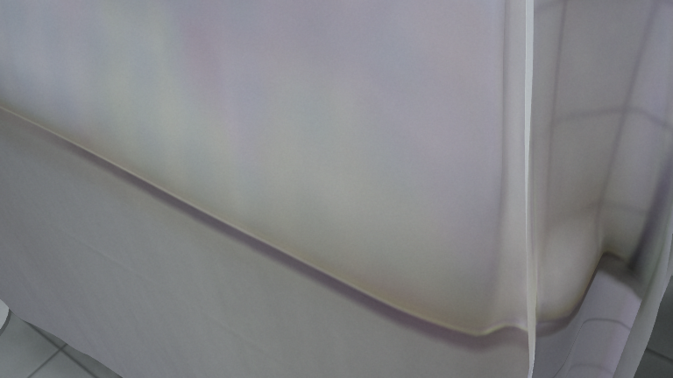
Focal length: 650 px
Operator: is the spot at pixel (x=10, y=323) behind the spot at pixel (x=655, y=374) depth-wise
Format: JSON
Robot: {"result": true}
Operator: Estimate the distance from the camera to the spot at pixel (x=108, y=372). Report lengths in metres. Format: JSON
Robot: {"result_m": 1.22}
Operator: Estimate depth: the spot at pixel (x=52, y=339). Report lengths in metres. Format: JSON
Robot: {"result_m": 1.29}
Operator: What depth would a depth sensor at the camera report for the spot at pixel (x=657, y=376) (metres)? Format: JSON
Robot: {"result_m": 1.11}
